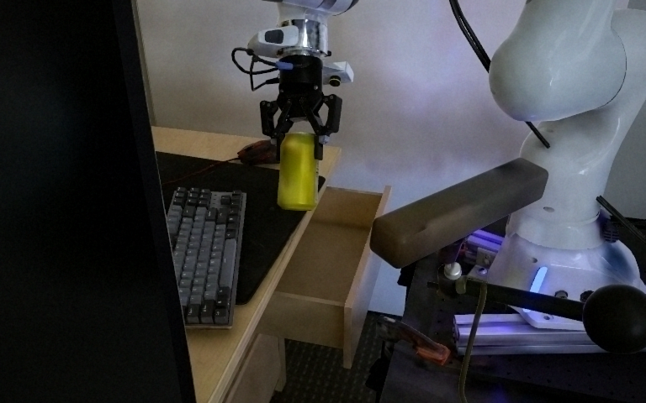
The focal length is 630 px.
Find the depth of the yellow green drink can at (303, 177).
approx. 1.008 meters
Depth reading at pixel (643, 139)?
approx. 2.157 meters
Which has the larger depth value, pixel (527, 46) or pixel (282, 198)?
pixel (282, 198)
